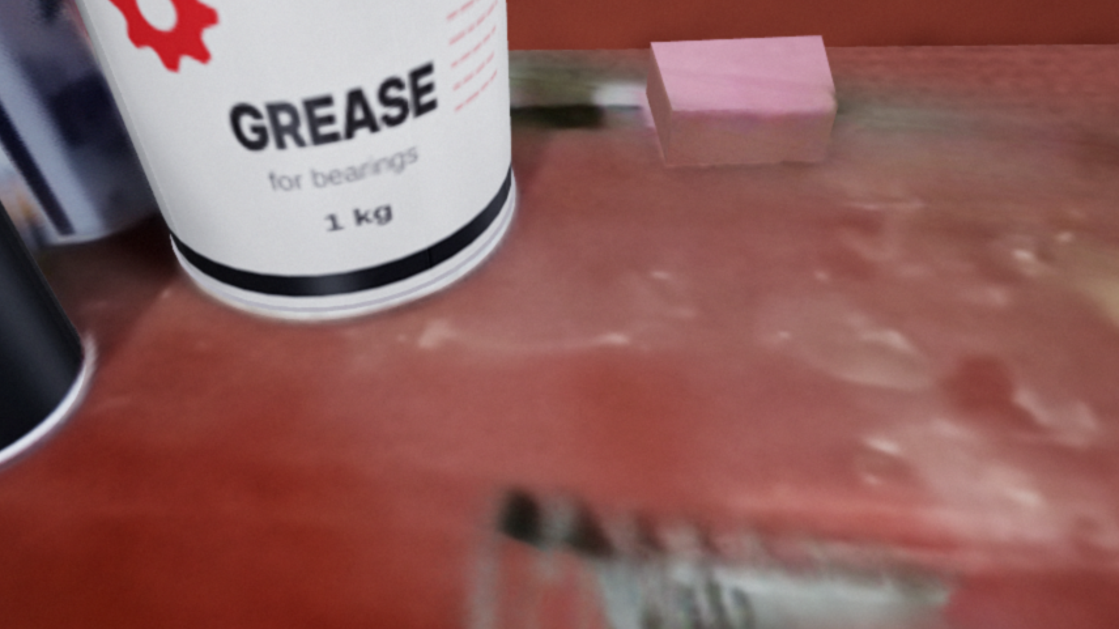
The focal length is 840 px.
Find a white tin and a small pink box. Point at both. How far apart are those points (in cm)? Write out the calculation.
White tin: at (324, 198), depth: about 21.7 cm
Small pink box: at (697, 81), depth: about 28.4 cm
Offset in the image plane: about 12.8 cm
Depth offset = 28.4 - 21.7 = 6.7 cm
Distance = sqrt(offset in the image plane^2 + depth offset^2) = sqrt(12.8^2 + 6.7^2) = 14.4 cm
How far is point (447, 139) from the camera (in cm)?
22.1
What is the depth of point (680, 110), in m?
0.272
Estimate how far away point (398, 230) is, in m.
0.230
